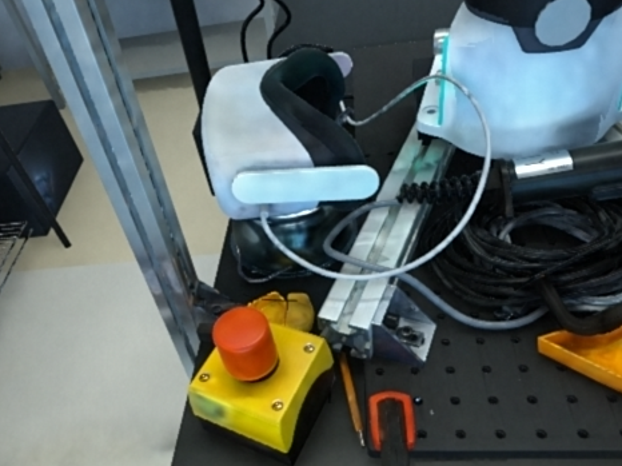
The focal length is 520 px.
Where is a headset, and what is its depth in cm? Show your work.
Pixel: (275, 155)
Edge pixels: (205, 157), (341, 125)
Apparent span = sqrt((341 - 205)^2 + (157 - 125)^2) = 140 px
True span: about 10.7 cm
Depth = focal length * true span / apparent span = 520 * 10.7 / 140 = 39.7 cm
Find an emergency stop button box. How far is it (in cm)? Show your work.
Pixel: (266, 375)
Edge pixels: (236, 443), (286, 326)
Apparent span = sqrt((286 - 236)^2 + (443 - 326)^2) = 127 px
True span: about 9.2 cm
Depth = focal length * true span / apparent span = 520 * 9.2 / 127 = 37.7 cm
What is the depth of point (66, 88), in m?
0.30
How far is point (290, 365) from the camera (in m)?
0.35
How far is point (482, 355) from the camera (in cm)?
38.9
